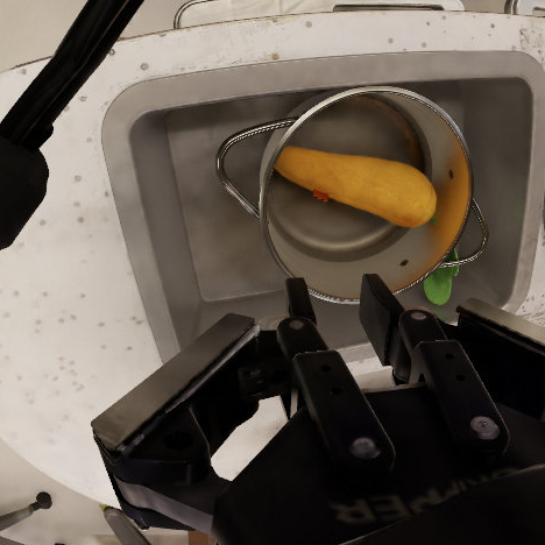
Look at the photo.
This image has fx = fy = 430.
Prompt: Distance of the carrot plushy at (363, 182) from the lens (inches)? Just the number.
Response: 9.8

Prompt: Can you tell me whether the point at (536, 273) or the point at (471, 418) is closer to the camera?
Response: point at (471, 418)

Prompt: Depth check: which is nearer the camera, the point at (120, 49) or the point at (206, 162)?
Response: point at (120, 49)

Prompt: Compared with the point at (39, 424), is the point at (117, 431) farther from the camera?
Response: No

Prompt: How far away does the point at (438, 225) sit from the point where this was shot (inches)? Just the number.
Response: 10.4

